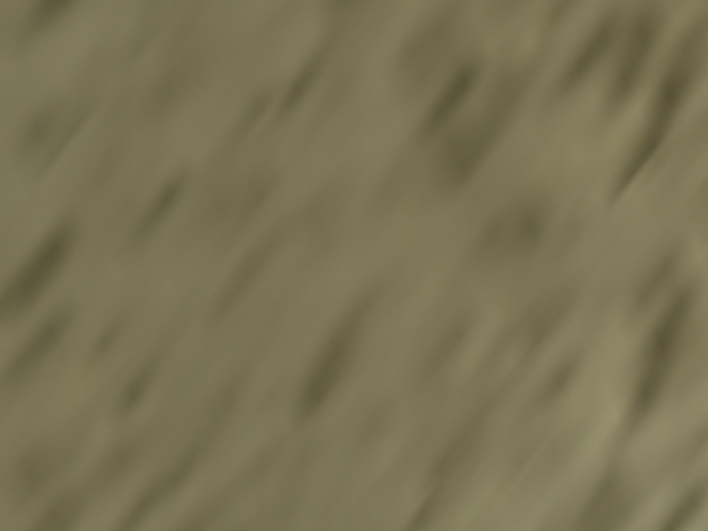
1. How far is the point at (322,16) from where the picture was taken in centimetres? A rough figure will do. Digits only.
42
2. How far does the point at (686,420) lie from the point of view of this shot in centimetres? A rough figure will do. Digits only.
47
3. Length of the straight line joining the point at (706,50) and the point at (418,242) in centimetres? A rough figure will do. Digits only.
3
4. need distance the point at (434,300) to the point at (697,496)
I need it in centimetres. A rough figure will do. Digits only.
4
5. Estimate the distance from the camera to the point at (697,496). I need it in centimetres. A rough figure will do. Digits only.
47
